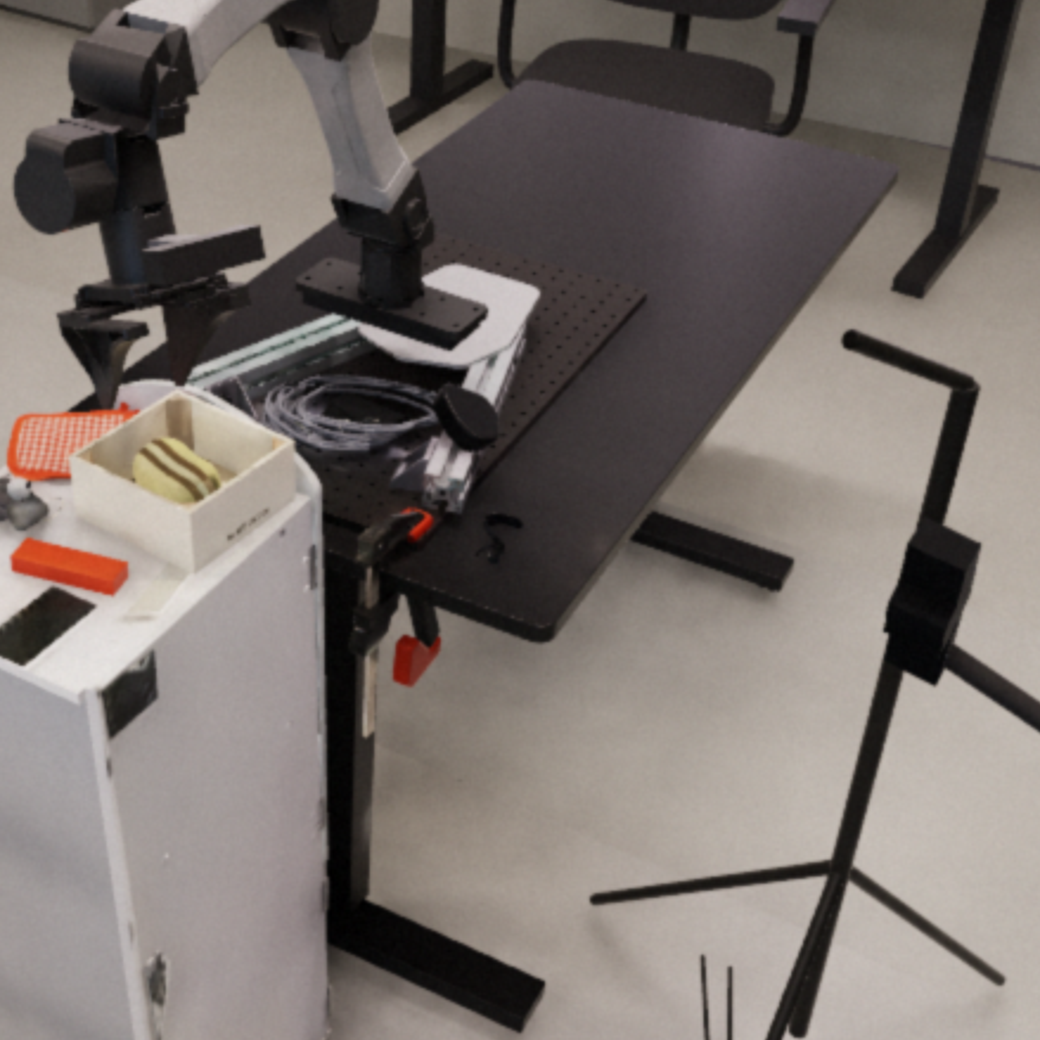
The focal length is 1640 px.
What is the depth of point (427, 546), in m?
1.588
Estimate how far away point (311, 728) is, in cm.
157.2
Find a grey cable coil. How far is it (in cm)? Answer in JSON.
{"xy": [451, 403], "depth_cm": 161.7}
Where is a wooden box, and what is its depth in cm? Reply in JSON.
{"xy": [110, 498], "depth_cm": 134.5}
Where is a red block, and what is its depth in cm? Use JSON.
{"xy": [117, 572], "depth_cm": 130.3}
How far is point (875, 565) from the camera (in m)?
2.789
